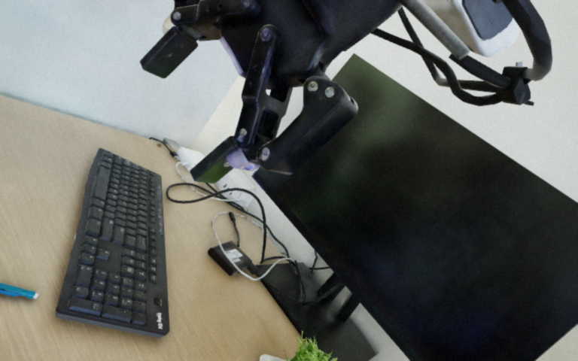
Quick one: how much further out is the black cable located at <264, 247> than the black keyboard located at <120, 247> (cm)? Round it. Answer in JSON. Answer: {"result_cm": 20}
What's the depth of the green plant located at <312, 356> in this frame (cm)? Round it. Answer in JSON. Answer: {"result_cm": 53}
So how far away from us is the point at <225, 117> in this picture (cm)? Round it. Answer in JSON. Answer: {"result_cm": 125}
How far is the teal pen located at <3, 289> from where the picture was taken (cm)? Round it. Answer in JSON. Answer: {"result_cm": 41}
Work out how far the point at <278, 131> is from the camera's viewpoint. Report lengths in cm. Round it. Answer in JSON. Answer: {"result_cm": 112}
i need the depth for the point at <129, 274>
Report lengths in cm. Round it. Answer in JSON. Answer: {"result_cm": 53}
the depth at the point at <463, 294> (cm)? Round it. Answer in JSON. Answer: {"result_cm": 61}
